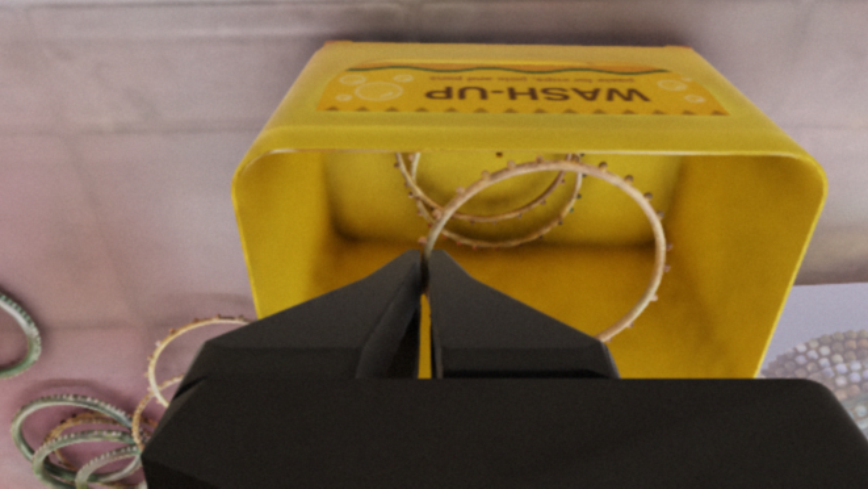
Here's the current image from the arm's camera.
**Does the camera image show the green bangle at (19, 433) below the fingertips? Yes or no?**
Yes.

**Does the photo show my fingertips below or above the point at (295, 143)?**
Below.

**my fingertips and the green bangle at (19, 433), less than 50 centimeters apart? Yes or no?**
Yes.

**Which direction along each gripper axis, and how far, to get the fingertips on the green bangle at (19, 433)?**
17.5 centimeters to the left / 12.8 centimeters down / 8.1 centimeters forward.

